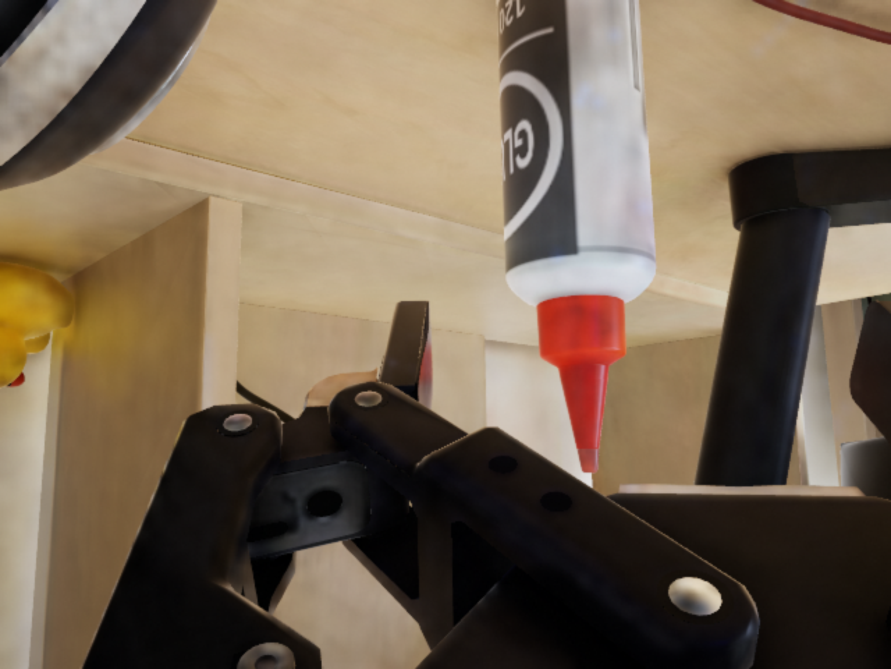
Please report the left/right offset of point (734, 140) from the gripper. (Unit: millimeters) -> Right: 87 millimetres
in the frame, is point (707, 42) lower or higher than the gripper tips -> Higher
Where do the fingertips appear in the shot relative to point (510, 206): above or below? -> Below
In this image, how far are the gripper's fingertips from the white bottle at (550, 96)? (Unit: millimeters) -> 72 millimetres
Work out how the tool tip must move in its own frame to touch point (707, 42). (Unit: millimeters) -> Right: 49 millimetres, up: 43 millimetres and forward: 145 millimetres
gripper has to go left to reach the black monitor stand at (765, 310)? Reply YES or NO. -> NO
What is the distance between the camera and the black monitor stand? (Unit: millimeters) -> 371 millimetres
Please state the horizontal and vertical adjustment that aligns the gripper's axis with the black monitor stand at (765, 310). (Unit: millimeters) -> Right: 105 millimetres and down: 81 millimetres
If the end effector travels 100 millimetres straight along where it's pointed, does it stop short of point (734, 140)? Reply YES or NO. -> YES
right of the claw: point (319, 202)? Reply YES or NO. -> NO
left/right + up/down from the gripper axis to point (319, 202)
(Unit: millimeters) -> Left: 117 millimetres and down: 48 millimetres
